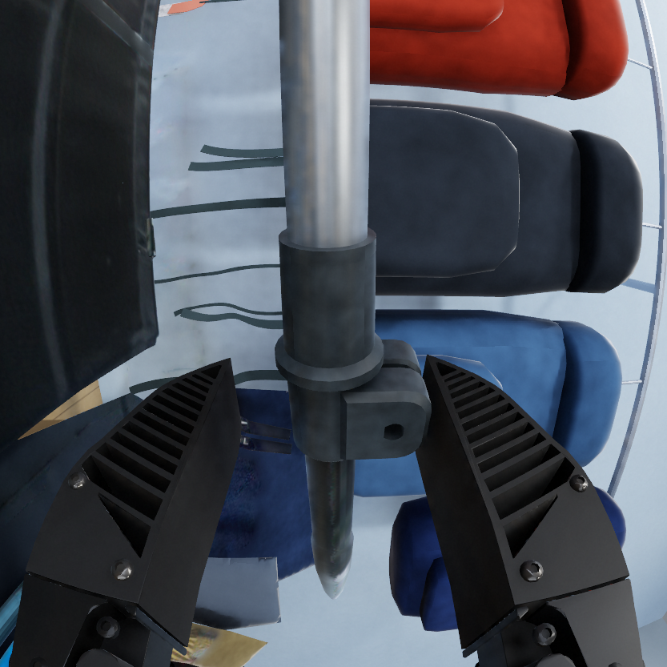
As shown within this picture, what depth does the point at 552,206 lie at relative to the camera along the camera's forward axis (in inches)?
19.36

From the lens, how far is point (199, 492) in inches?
2.86

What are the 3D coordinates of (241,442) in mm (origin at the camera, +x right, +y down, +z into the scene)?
(-164, 193, 679)

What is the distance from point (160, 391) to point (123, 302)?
261 millimetres

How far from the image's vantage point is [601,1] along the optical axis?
368mm

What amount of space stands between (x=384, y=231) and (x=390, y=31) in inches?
11.72

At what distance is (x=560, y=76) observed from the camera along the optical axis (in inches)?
18.65

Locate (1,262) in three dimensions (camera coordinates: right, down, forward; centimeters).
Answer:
(-17.6, -3.8, 15.8)

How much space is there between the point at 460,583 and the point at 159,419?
0.225ft

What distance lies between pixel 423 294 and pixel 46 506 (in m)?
0.54

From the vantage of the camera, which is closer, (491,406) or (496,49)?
(491,406)

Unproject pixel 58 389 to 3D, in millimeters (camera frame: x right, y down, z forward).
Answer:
(-175, 35, 212)

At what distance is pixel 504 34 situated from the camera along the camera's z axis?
427mm

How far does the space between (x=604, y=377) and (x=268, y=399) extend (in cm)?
59.5

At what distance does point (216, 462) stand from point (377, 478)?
1.645ft

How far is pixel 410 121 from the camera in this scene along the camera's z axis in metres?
0.42

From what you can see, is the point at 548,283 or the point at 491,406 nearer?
the point at 491,406

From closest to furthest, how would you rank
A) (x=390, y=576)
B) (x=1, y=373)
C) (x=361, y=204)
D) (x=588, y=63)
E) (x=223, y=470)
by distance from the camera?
1. (x=361, y=204)
2. (x=223, y=470)
3. (x=1, y=373)
4. (x=588, y=63)
5. (x=390, y=576)

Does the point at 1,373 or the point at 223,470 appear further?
the point at 1,373

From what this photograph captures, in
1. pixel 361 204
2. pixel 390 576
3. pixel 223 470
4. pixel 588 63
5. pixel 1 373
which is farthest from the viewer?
pixel 390 576

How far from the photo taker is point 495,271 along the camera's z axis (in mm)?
521

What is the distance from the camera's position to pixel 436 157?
1.425 feet

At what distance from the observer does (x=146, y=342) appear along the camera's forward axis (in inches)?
13.57
